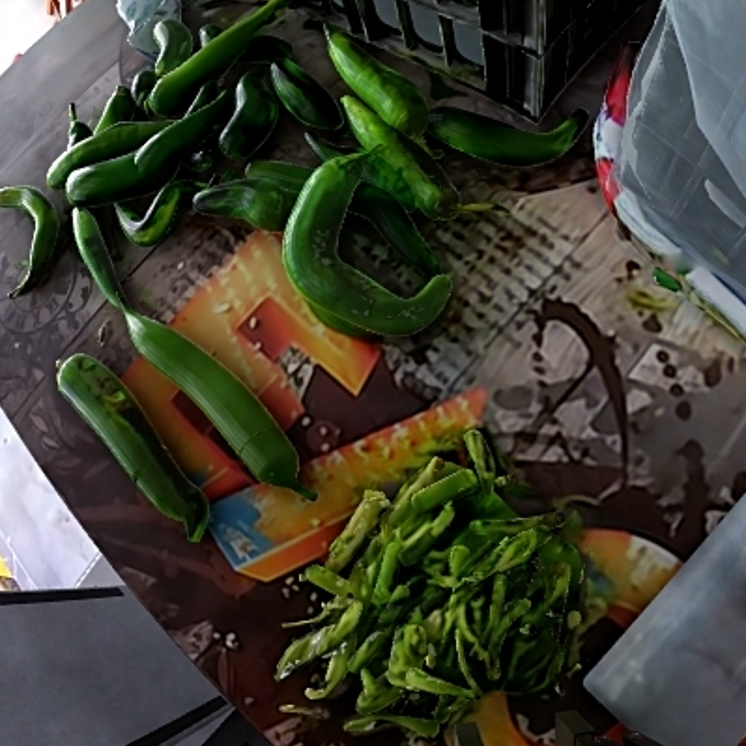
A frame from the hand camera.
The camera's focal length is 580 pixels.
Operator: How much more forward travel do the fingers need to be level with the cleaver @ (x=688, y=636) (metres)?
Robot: Roughly 0.059 metres.
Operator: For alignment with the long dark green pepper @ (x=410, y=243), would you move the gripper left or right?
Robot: Left.
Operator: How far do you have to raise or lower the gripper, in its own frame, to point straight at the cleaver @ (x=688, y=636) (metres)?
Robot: 0.016 metres up.
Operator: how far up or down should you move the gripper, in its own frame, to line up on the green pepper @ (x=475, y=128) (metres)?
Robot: 0.283 metres up.
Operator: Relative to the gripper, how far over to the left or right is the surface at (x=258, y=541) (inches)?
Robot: 4.2 inches to the left.
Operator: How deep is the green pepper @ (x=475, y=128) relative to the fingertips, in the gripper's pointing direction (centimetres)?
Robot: Roughly 7.9 centimetres.
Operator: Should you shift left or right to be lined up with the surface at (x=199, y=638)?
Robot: Left.
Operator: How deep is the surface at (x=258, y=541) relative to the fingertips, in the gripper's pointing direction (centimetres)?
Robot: Roughly 9.7 centimetres.
